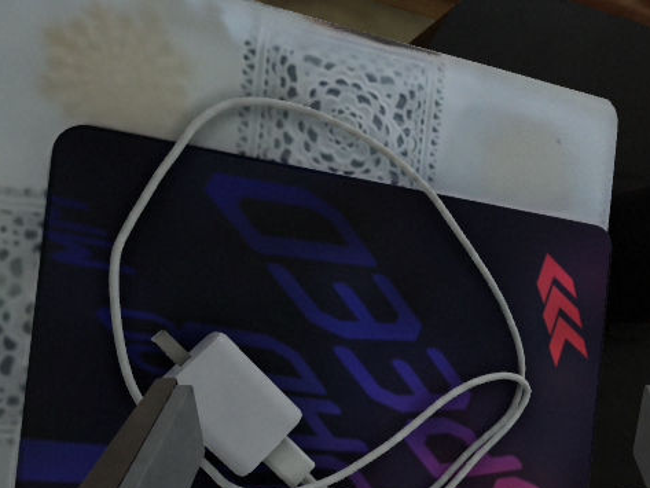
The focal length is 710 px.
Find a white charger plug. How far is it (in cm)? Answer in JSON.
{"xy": [242, 432], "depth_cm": 30.9}
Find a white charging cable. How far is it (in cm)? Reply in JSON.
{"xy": [505, 425], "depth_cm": 39.0}
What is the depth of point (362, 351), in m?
0.361
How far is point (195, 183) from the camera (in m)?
0.324
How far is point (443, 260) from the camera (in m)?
0.380
